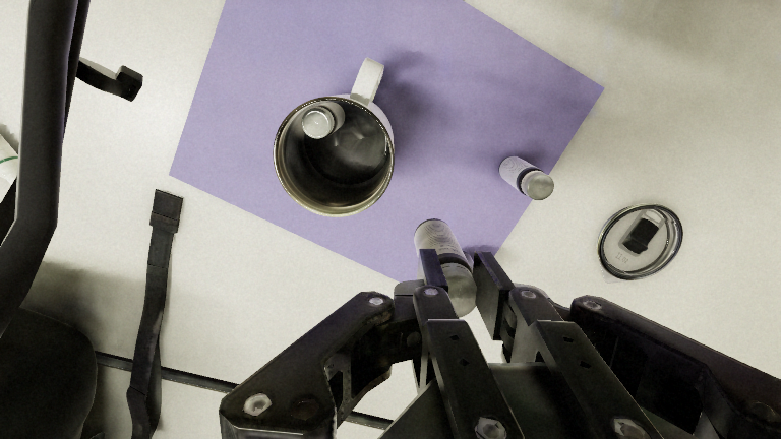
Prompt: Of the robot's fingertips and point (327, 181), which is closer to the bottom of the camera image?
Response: the robot's fingertips

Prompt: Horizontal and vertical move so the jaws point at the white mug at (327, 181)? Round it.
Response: left 8 centimetres; up 0 centimetres

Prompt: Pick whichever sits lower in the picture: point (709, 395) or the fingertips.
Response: point (709, 395)

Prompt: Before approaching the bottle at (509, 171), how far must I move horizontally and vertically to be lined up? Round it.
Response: right 8 centimetres; up 1 centimetre

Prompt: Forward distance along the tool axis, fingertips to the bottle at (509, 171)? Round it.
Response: 17 centimetres

